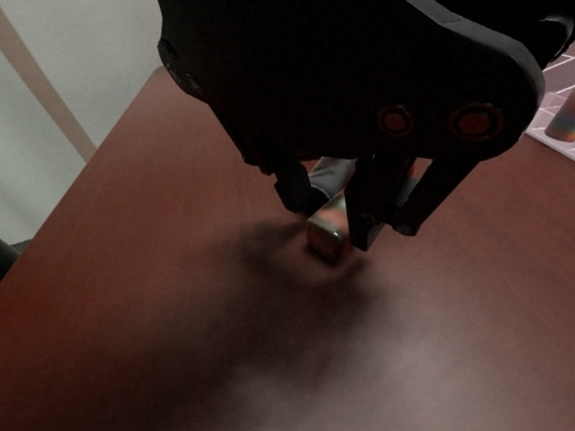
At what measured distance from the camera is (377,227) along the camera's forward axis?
95 mm

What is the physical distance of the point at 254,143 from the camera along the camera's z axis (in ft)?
0.291

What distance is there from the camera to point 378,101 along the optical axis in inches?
1.53

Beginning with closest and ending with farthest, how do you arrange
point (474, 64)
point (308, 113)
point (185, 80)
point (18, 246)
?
point (474, 64) < point (308, 113) < point (185, 80) < point (18, 246)

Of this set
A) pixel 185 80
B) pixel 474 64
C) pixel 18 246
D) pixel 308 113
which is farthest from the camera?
pixel 18 246

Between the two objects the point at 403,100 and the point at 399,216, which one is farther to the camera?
the point at 399,216

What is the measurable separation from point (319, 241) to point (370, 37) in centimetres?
9.2

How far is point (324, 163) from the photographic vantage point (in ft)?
0.462

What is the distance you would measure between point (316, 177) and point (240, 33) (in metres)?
0.091

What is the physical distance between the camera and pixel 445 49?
0.029 m

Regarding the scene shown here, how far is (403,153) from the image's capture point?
0.044 m

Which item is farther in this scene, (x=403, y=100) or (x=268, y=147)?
(x=268, y=147)

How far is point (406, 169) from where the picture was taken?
0.241 ft

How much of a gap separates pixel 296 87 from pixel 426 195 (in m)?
0.036

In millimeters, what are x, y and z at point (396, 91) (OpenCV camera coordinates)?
(16, -18, 36)

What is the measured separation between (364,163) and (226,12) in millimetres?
45

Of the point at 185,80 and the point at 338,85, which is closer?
the point at 338,85

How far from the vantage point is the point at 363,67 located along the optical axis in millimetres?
36

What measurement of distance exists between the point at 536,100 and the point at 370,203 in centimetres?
4.4

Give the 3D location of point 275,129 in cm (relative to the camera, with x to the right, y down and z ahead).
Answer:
(-0.3, -2.3, 6.3)

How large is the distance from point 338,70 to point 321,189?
8.8 cm

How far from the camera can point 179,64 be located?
6.8cm

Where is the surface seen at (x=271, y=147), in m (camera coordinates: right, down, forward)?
(-0.006, -0.026, 0.090)
